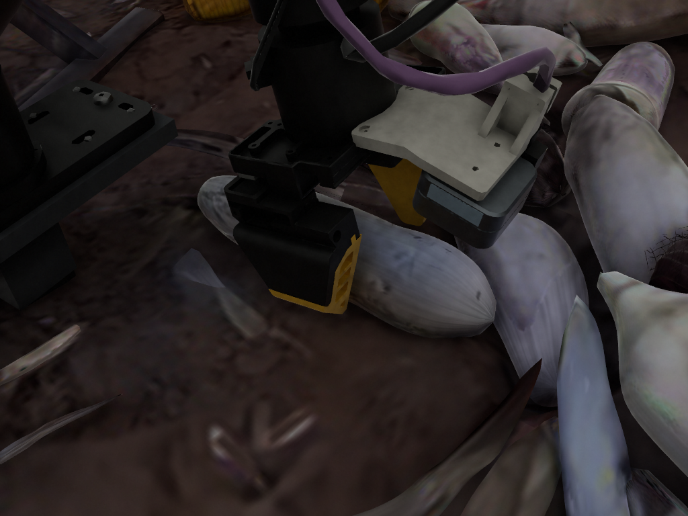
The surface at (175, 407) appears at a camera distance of 39.3 cm.
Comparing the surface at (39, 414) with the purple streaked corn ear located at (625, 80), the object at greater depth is the purple streaked corn ear located at (625, 80).
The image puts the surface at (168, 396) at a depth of 39.8 cm.
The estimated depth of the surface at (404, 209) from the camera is 45.7 cm.
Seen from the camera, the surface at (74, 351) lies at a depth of 42.2 cm.
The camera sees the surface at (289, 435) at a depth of 37.5 cm.
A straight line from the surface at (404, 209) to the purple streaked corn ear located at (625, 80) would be 17.7 cm long.
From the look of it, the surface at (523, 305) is 38.5 cm from the camera.
